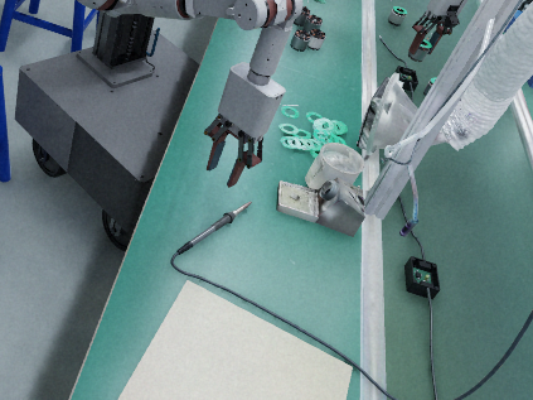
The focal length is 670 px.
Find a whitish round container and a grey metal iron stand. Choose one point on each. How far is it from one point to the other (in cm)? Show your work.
Whitish round container: at (347, 169), depth ≈ 129.4 cm
Grey metal iron stand: at (335, 212), depth ≈ 122.0 cm
Offset across the image ≈ 8.8 cm
Depth offset = 129.4 − 122.0 = 7.4 cm
Distance = √(offset across the image² + depth offset²) = √(8.8² + 7.4²) = 11.5 cm
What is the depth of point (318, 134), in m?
1.468
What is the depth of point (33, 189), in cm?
217.9
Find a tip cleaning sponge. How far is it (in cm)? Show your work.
Location: (294, 193)
Opposite edges: (281, 193), (316, 204)
Size in the image = √((316 − 281)² + (204 − 193)²) = 37 px
True size ≈ 7.0 cm
Distance = focal length × true size / size in the image = 670 × 7.0 / 37 = 126.8 cm
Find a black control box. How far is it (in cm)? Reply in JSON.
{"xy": [417, 271], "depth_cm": 121.9}
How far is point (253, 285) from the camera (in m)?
1.097
